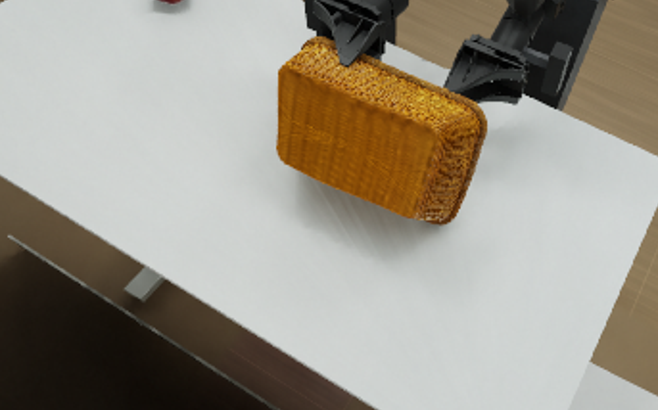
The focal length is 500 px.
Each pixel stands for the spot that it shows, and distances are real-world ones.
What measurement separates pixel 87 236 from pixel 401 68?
124.8cm

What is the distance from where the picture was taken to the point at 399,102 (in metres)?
0.63

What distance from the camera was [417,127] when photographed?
0.61 metres

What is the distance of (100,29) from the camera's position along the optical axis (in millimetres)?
1064

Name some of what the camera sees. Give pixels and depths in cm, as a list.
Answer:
- orange brown wicker basket [369, 131]: 64.8 cm

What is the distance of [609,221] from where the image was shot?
72.6 centimetres

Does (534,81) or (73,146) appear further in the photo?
(534,81)

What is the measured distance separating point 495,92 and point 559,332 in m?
0.38

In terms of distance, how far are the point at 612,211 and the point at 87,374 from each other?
1422 mm

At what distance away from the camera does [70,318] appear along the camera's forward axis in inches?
63.66

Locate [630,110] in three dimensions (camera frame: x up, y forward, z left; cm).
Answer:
(38.5, 185.1, -119.3)

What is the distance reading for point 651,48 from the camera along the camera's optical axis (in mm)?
2029

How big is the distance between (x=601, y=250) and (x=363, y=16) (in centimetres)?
48.5

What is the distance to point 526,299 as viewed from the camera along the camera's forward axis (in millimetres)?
672

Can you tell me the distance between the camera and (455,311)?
67.6cm

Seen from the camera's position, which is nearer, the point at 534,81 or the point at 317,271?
the point at 317,271

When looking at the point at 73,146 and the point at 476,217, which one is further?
the point at 73,146

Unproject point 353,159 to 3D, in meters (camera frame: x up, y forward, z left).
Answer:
(0.057, 0.679, -0.038)
